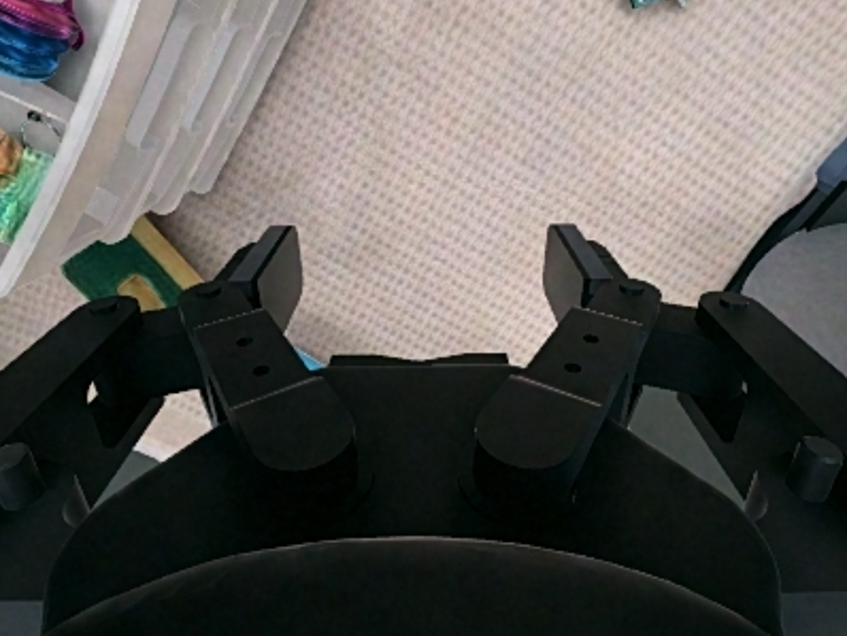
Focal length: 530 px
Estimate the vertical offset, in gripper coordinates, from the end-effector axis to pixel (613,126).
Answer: Down by 1.5 centimeters
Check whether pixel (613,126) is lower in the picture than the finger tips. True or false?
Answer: False
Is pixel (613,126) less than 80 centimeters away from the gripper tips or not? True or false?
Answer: True
